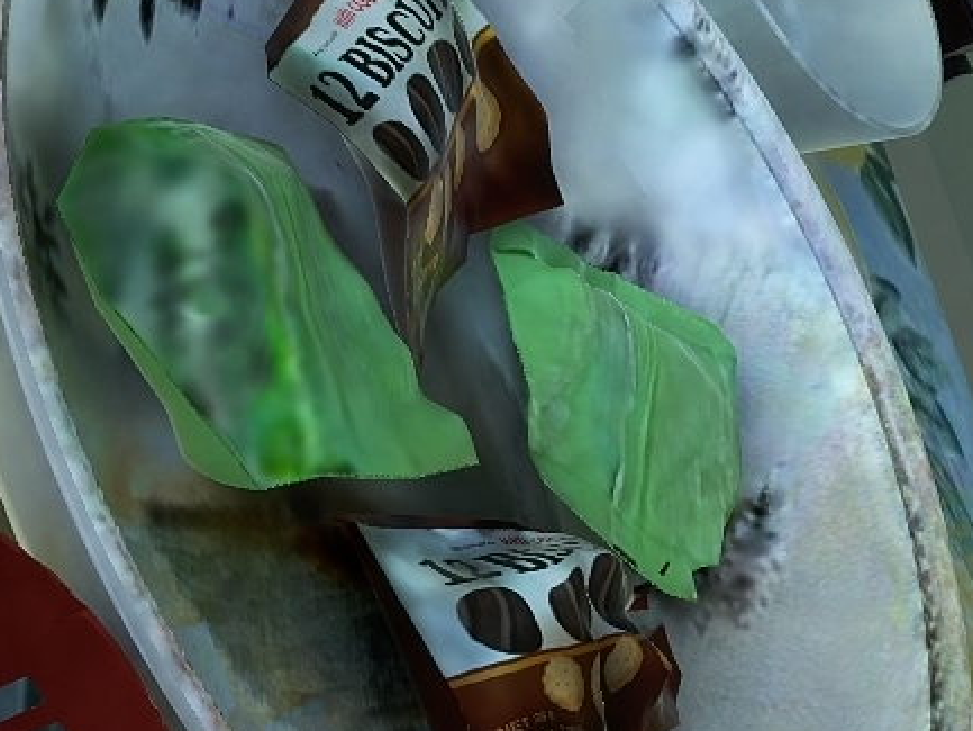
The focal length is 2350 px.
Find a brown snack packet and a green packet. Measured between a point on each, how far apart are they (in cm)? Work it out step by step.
Brown snack packet: pixel (499, 707), depth: about 50.4 cm
Green packet: pixel (293, 387), depth: about 48.4 cm
Gap in the image plane: about 8.2 cm
Depth gap = 50.4 - 48.4 = 2.0 cm
Distance = sqrt(gap in the image plane^2 + depth gap^2) = sqrt(8.2^2 + 2.0^2) = 8.4 cm
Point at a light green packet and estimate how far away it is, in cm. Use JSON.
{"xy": [661, 471], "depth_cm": 58.9}
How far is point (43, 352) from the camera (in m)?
0.389
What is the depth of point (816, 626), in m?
0.612
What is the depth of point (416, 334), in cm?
55.6
